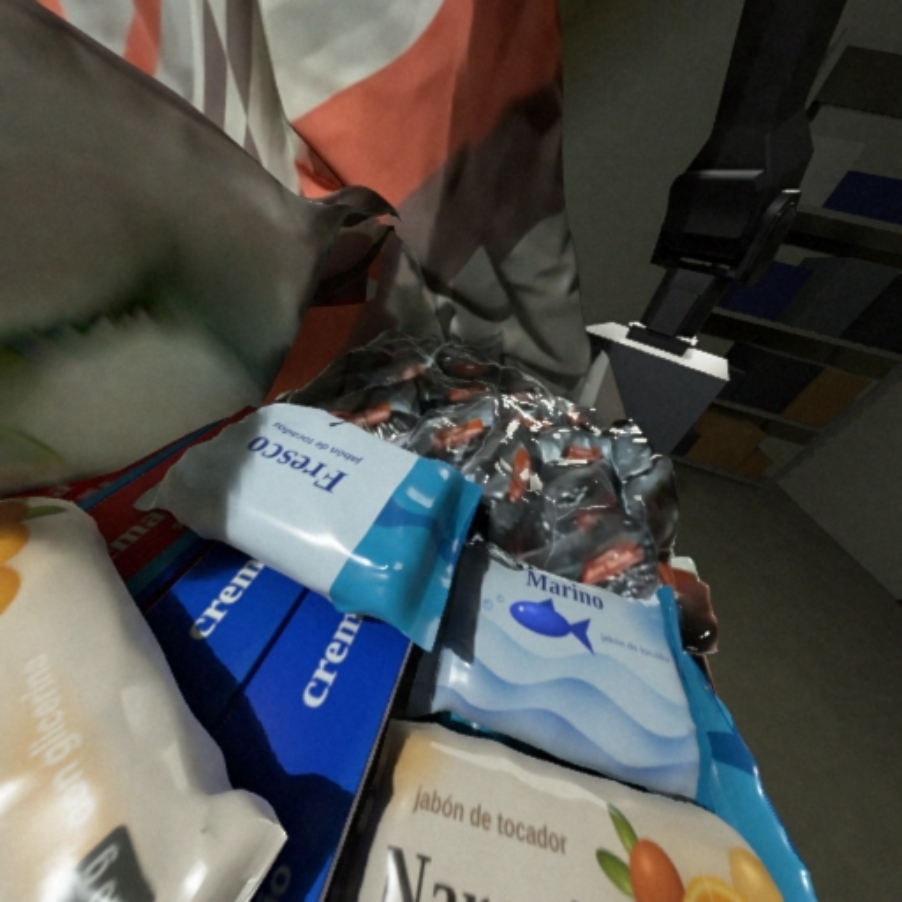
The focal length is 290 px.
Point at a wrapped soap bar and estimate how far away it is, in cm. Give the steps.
Pixel: (279, 483)
Edge pixels: (187, 449), (456, 564)
Apparent size = sqrt((456 - 187)**2 + (564 - 449)**2) = 293 px
Physical size ~ 9.4 cm
Depth = focal length * physical size / apparent size = 290 * 9.4 / 293 = 9.3 cm
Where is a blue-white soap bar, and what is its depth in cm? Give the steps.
Pixel: (564, 680)
Edge pixels: (560, 758), (612, 593)
Apparent size = sqrt((612 - 560)**2 + (758 - 593)**2) = 173 px
Physical size ~ 6.4 cm
Depth = focal length * physical size / apparent size = 290 * 6.4 / 173 = 10.7 cm
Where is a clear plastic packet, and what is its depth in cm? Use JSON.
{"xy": [460, 395], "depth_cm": 21.1}
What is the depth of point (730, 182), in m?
0.216
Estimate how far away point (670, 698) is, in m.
0.108
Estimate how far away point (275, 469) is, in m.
0.093
